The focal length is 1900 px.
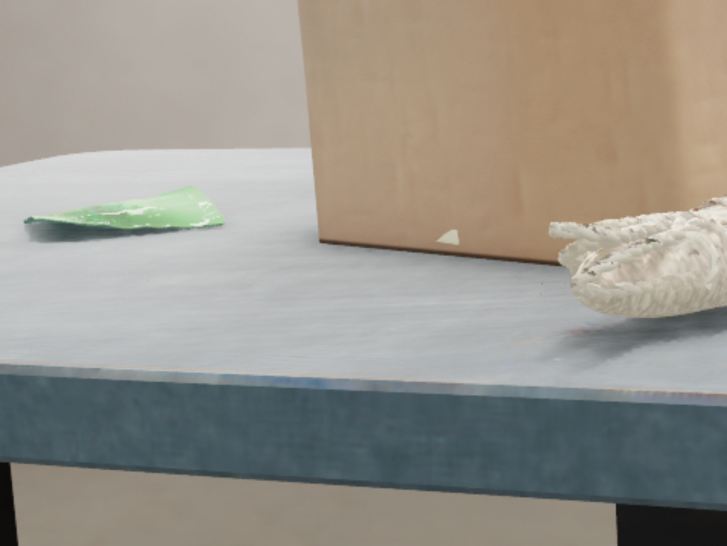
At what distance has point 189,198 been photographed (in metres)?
1.048

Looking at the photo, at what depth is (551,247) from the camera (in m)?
0.804

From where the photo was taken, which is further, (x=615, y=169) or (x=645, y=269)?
(x=615, y=169)

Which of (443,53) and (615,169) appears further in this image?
(443,53)

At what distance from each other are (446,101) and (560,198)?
75 mm

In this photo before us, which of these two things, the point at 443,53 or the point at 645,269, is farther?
the point at 443,53

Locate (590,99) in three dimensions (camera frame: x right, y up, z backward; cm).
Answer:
(9.2, 7.0, -76.9)

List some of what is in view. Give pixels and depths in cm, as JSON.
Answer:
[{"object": "green packet", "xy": [154, 215], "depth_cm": 100.1}]

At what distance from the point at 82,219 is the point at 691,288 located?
0.434 m

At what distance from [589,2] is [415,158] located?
131 mm

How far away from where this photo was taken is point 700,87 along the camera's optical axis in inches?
29.21

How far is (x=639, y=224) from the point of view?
63.8 centimetres

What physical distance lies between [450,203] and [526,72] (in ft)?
0.259

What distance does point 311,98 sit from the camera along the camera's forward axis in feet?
2.962

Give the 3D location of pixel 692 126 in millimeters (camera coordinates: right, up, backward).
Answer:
(129, 57, -742)

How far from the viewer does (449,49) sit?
0.824 m

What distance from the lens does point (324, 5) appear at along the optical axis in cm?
87.9

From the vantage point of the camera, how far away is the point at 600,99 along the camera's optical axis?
2.511 ft
